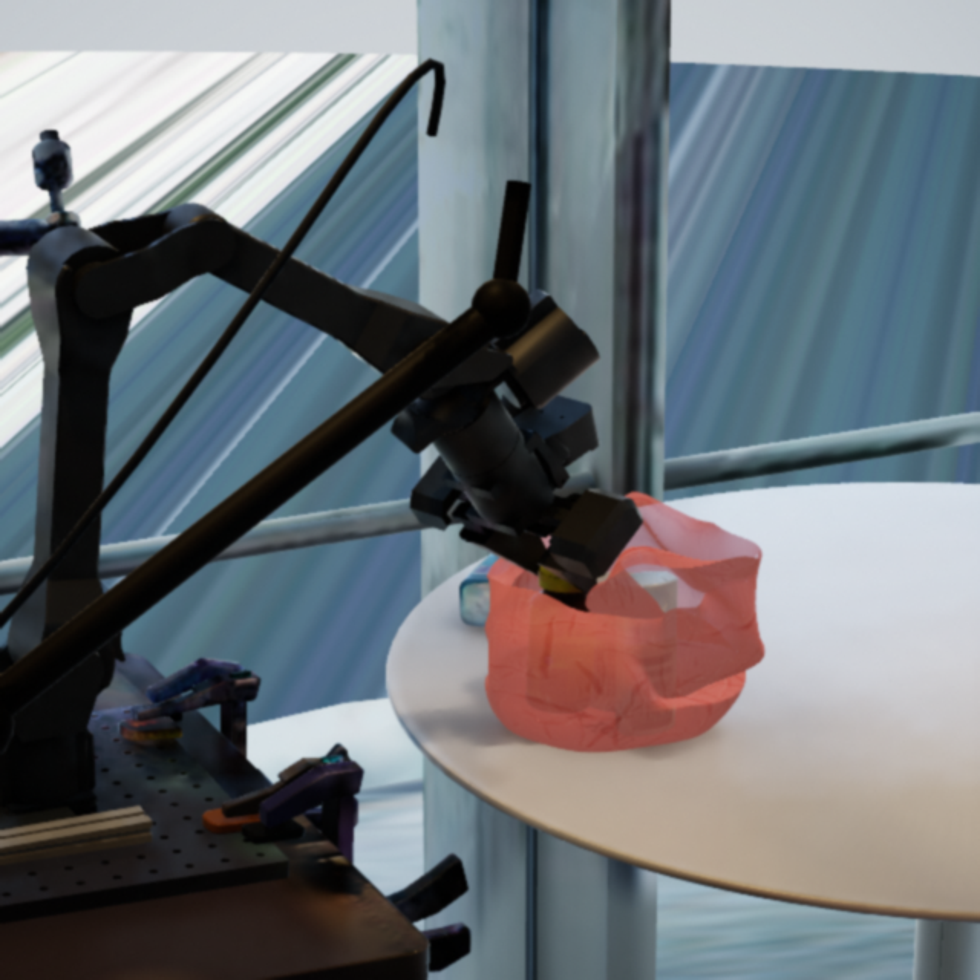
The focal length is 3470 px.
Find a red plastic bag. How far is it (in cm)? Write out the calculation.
Location: (620, 657)
Edges: (485, 621), (757, 621)
Size in the image = 757 - 485 = 272 px
Real size: about 20.0 cm
Distance = focal length * real size / size in the image = 3470 * 20.0 / 272 = 255.1 cm
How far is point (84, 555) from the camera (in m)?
2.34
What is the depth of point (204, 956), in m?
2.22
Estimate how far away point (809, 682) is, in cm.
268.3
